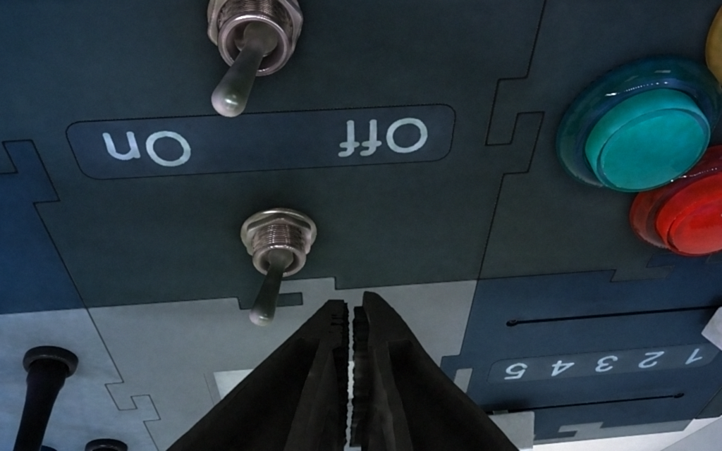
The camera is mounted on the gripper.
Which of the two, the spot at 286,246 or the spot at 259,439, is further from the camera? the spot at 286,246
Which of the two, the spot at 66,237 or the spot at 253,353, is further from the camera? the spot at 253,353
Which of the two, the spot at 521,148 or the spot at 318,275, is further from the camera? the spot at 318,275
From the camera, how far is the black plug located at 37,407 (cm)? approx. 16.5cm
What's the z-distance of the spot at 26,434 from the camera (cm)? approx. 16.0cm
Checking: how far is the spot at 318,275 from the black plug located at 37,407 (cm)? approx. 7.9cm
